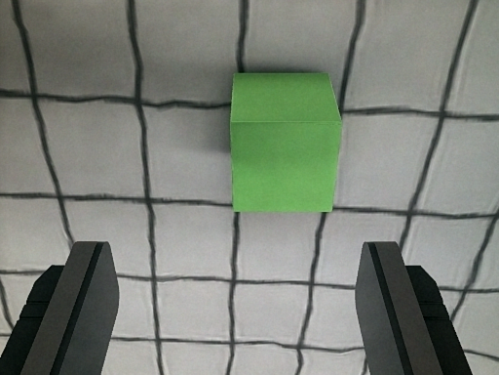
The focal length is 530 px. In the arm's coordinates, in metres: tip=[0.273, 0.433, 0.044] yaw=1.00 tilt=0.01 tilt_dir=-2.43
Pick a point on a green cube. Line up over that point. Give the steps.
Green cube: at (280, 167)
Going straight down, the gripper lands at: (241, 149)
Offset right in the image ≈ 0.012 m
Offset up in the image ≈ -0.006 m
Image right, in the arm's axes = (cos(yaw), sin(yaw)) = (cos(1.00), sin(1.00)) = (0.540, 0.841)
Image up, in the arm's axes = (-sin(yaw), cos(yaw)) = (-0.841, 0.540)
Move = offset right * image right + offset up * image up = 0.012 * (0.540, 0.841) + (-0.006) * (-0.841, 0.540) = (0.012, 0.007) m
Goal = tip + move = (0.273, 0.433) + (0.012, 0.007) = (0.285, 0.440) m
Distance to move = sqrt(0.012^2 + 0.007^2) = 0.014 m
Lined up already (within 0.02 m)? 0.014 < 0.02, so yes
